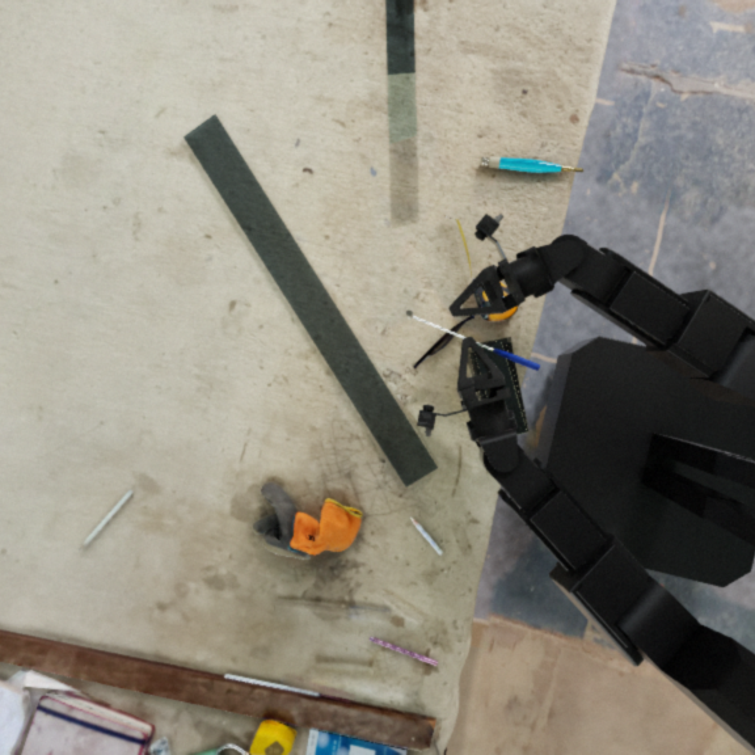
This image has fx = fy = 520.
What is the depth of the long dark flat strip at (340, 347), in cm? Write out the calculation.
True size ≈ 73.3 cm
Edges: (199, 125), (422, 476)
Size in the image = sqrt((422 - 199)^2 + (476 - 125)^2) = 416 px
Distance = focal length * true size / size in the image = 520 * 73.3 / 416 = 91.6 cm
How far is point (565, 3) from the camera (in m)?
0.880
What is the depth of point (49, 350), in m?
0.933
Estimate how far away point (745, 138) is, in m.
1.662
